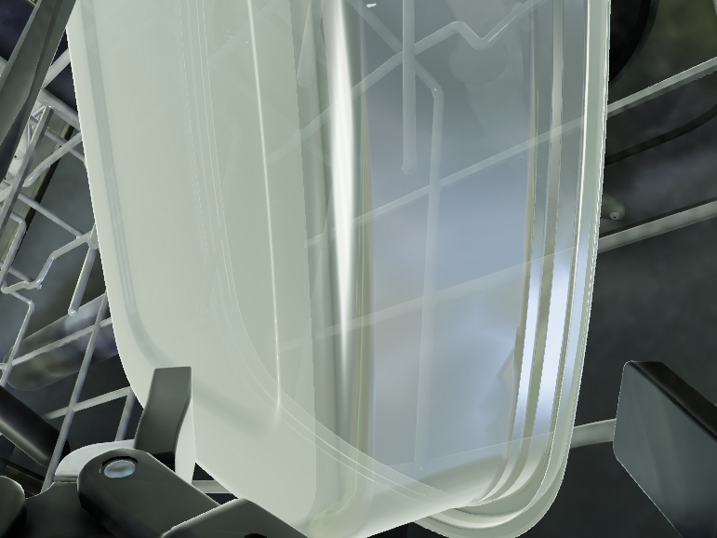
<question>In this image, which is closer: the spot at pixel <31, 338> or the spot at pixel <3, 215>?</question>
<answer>spot at pixel <3, 215></answer>
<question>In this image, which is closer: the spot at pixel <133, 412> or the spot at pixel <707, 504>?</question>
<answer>spot at pixel <707, 504></answer>
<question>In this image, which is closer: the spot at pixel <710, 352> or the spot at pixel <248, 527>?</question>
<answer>spot at pixel <248, 527></answer>
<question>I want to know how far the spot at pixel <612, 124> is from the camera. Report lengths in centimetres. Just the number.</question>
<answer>80.9</answer>
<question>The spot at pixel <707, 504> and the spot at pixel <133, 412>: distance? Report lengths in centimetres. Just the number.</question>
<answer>56.1</answer>
